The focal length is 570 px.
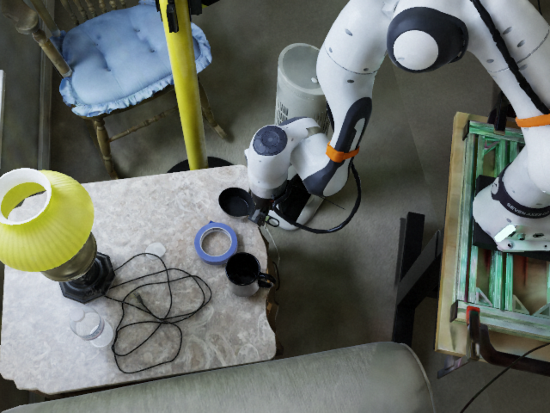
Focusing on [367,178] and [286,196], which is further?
[367,178]

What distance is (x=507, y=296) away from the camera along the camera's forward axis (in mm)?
1214

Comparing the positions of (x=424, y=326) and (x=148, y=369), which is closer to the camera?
(x=148, y=369)

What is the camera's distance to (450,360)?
1250 millimetres

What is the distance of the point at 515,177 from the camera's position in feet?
3.611

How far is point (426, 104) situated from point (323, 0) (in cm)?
69.4

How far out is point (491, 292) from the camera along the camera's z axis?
4.076ft

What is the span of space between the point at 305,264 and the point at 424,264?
21.93 inches

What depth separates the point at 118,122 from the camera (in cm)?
226.9

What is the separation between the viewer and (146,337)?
135.2cm

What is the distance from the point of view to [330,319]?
1.941 m

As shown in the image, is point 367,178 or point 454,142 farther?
point 367,178

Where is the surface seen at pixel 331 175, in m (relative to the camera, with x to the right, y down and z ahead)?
(0.113, -0.061, 1.145)

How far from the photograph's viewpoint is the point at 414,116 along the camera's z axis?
231.1cm

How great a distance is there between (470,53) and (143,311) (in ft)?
6.025

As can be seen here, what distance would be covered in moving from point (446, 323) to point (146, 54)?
49.30 inches

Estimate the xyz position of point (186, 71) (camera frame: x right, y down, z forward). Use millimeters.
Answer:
(-220, -336, 1424)
